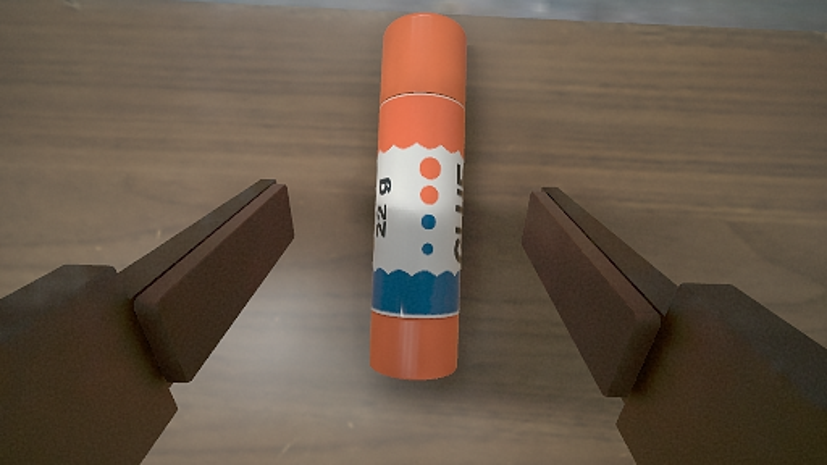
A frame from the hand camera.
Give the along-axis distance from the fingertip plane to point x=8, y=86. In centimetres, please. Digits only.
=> 5.4
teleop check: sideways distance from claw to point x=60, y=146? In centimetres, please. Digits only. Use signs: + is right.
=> -12.9
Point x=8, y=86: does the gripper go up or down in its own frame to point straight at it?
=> up
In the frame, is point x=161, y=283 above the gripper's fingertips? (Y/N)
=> N
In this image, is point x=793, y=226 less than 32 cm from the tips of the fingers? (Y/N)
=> Y
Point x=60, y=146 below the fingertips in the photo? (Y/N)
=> N
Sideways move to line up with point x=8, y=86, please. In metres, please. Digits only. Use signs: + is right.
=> -0.150
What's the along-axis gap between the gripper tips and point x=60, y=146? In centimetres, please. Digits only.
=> 4.3
